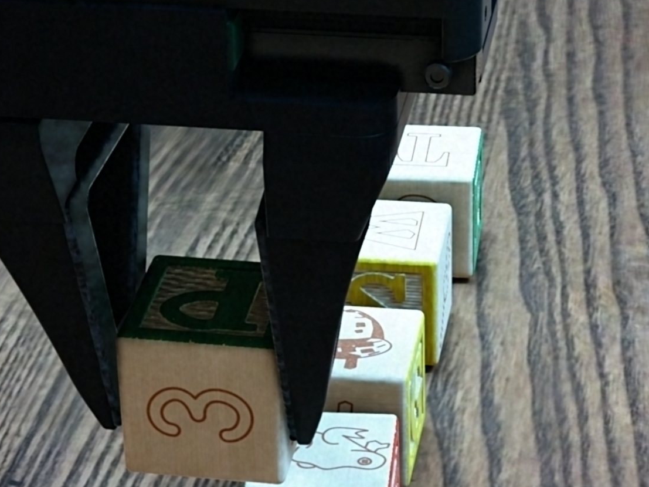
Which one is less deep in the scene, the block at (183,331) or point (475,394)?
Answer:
block at (183,331)
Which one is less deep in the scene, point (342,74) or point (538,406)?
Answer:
point (342,74)
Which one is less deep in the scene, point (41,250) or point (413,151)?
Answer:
point (41,250)
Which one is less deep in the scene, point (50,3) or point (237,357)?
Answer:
point (50,3)
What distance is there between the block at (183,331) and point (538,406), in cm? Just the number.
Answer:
16.3
